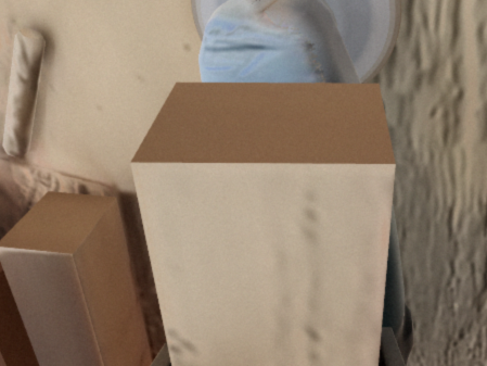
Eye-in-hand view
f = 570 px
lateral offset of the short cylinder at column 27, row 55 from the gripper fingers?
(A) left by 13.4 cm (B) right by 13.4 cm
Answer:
A
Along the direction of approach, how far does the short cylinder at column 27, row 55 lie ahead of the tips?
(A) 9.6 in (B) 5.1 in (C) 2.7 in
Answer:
B
